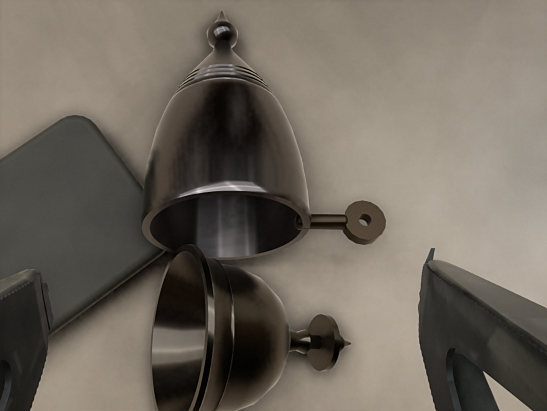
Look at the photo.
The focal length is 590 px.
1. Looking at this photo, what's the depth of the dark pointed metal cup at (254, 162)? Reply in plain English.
The dark pointed metal cup at (254, 162) is at a depth of 0.155m.
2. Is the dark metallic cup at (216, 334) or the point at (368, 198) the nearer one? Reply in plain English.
Of the dark metallic cup at (216, 334) and the point at (368, 198), nearest the camera position is the dark metallic cup at (216, 334).
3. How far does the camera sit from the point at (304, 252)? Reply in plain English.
The point at (304, 252) has a depth from the camera of 0.204m.
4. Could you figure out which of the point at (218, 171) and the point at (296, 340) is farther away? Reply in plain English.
Of the point at (218, 171) and the point at (296, 340), the one farther from the camera is the point at (296, 340).
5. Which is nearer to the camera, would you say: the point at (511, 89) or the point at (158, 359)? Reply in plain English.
Looking at the point at (511, 89) and the point at (158, 359), the camera sits closer to the point at (158, 359).
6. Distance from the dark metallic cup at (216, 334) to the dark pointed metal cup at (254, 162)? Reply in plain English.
The dark pointed metal cup at (254, 162) and the dark metallic cup at (216, 334) sit about 0.045m from each other.
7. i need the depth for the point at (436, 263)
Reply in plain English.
The scene depth at the point at (436, 263) is 0.106m.
